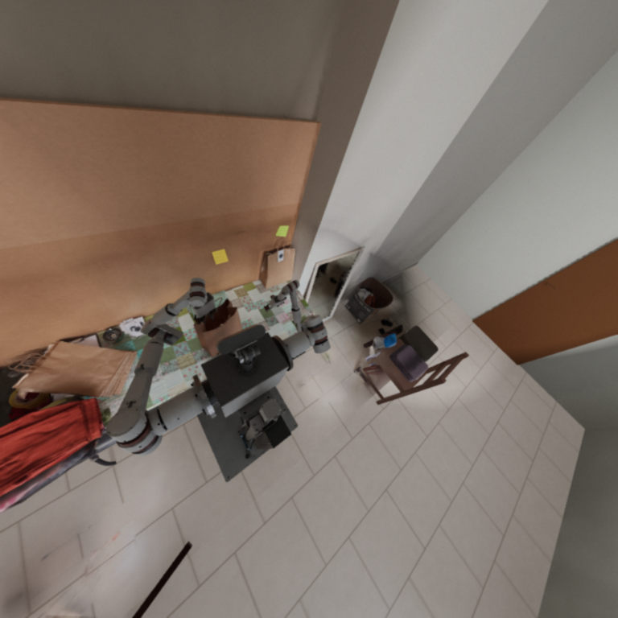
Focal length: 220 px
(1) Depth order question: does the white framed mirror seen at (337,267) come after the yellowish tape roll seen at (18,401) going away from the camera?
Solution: yes
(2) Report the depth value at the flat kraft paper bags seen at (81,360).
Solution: 44.3 inches
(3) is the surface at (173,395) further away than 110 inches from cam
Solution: no
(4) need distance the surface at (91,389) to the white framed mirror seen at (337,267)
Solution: 68.5 inches
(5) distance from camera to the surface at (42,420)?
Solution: 35.8 inches
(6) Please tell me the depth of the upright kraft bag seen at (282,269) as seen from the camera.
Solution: 66.8 inches
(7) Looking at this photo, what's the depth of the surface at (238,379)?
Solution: 30.1 inches
